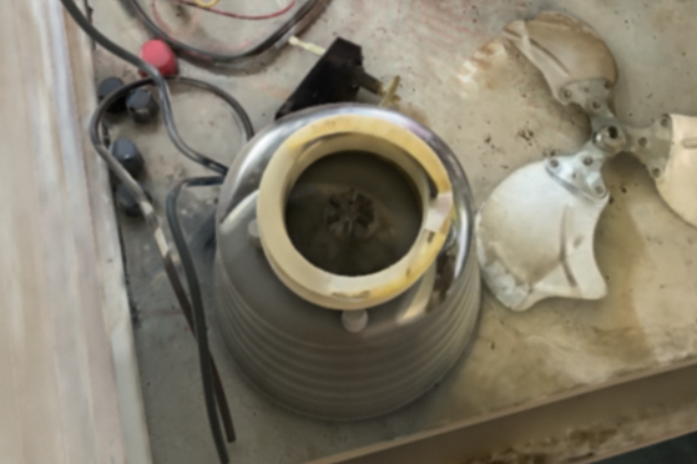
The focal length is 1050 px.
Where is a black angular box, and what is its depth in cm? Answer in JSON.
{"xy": [328, 79], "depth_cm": 73.0}
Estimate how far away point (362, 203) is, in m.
0.55
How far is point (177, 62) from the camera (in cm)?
76.2
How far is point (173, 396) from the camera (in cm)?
66.3
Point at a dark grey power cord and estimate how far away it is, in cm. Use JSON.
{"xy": [208, 381], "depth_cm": 58.7}
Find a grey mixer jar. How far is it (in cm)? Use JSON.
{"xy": [324, 336], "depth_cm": 55.7}
